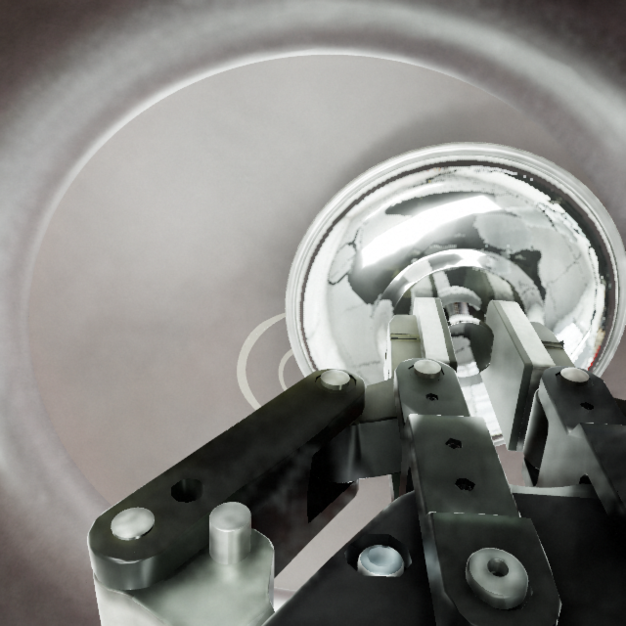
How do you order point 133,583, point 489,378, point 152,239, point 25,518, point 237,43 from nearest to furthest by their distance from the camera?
point 133,583 → point 489,378 → point 237,43 → point 152,239 → point 25,518

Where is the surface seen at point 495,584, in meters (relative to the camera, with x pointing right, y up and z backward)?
(0.019, -0.029, -0.067)

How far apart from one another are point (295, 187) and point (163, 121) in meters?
0.046

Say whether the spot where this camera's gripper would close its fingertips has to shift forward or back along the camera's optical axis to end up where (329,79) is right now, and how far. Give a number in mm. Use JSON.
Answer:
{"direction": "forward", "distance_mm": 23}

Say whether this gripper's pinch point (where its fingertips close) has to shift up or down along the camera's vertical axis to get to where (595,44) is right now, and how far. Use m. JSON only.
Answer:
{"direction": "up", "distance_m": 0.079}

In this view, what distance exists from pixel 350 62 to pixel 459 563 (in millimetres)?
158

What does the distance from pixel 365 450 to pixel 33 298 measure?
157mm

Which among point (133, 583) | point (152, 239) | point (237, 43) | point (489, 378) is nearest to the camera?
point (133, 583)

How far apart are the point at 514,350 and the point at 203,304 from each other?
120 mm

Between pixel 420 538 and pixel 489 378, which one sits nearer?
pixel 420 538

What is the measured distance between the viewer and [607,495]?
3.49 inches

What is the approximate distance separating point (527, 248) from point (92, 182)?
5.46 inches

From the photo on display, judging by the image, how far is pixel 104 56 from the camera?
0.185 m

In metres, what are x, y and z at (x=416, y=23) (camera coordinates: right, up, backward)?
(0.030, 0.083, -0.182)

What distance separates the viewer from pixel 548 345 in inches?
5.81

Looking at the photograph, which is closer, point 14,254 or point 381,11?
point 381,11

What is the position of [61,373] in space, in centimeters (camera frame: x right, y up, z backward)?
(-9.6, -2.3, -24.1)

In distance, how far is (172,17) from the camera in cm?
18.0

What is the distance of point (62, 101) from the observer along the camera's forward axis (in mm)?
192

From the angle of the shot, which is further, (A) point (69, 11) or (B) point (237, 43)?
(B) point (237, 43)

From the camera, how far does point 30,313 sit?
23.1 centimetres

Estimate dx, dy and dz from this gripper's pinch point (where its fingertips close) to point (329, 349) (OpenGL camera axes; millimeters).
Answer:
(-34, -5, -9)

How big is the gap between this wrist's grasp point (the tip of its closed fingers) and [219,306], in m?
0.091

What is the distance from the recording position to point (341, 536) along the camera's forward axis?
26.8 centimetres

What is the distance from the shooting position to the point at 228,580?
8.5 cm

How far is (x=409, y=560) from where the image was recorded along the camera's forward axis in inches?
3.28

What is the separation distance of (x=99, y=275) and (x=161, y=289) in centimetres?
2.2
